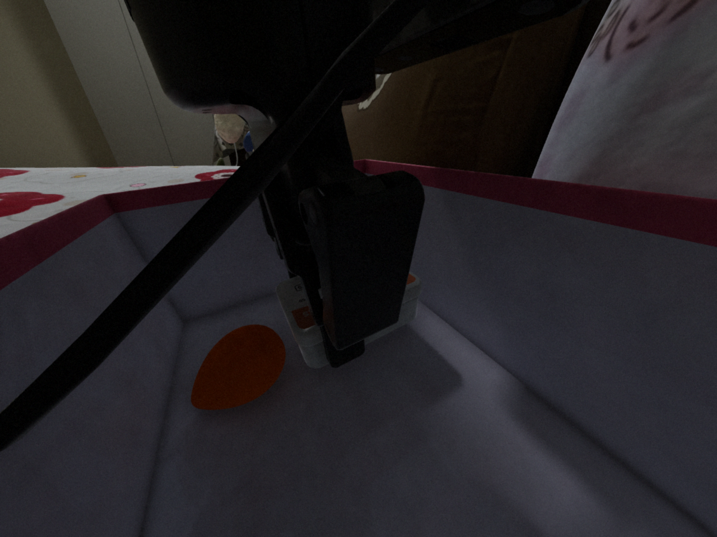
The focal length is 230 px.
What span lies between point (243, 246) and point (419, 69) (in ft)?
0.732

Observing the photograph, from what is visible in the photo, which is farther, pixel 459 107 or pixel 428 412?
pixel 459 107

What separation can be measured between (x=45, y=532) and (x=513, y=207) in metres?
0.197

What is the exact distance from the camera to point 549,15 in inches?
3.06

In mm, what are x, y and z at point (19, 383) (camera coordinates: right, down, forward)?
(-102, 35, 70)

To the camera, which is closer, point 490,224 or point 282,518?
point 282,518

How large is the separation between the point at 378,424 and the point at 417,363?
0.045 meters

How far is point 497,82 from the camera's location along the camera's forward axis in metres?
0.170

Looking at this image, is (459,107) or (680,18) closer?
(680,18)

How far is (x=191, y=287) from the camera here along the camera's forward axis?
19.4cm

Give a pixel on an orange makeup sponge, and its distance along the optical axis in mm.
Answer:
(254, 372), 119 mm

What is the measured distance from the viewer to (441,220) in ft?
0.507

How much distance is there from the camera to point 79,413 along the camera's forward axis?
0.279ft

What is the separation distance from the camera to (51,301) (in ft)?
0.290

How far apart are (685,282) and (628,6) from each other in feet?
0.416

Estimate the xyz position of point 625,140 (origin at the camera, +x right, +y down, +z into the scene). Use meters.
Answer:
(0.116, -0.056, 0.101)

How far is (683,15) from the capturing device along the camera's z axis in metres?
0.086

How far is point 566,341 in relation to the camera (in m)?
0.108
